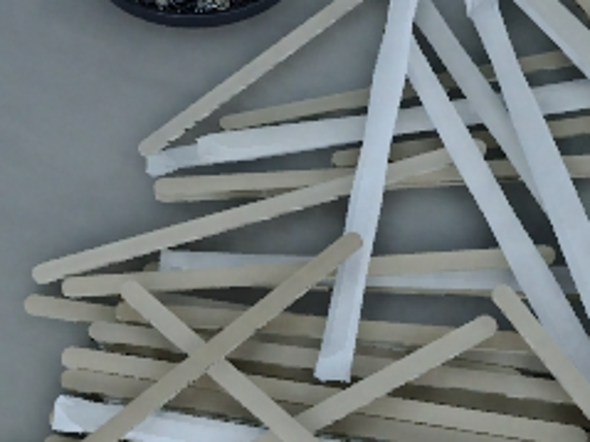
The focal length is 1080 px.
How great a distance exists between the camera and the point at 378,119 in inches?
12.89

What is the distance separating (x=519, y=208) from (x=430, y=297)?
0.041 m

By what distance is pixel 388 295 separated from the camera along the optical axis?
309 mm

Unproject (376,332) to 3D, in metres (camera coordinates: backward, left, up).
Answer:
(-0.299, -0.022, -0.031)

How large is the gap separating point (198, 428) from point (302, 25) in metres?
0.142

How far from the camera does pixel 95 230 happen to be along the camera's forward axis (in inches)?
12.56

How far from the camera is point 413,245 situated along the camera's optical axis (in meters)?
0.318

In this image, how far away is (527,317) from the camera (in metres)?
0.286

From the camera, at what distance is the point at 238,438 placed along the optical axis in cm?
27.7

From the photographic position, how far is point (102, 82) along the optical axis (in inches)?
13.68

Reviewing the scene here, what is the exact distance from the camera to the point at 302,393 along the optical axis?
28.7 centimetres

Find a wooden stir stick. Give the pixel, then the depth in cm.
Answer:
[159, 134], 33.2 cm

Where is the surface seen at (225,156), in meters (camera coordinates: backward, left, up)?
(-0.328, 0.021, 0.020)
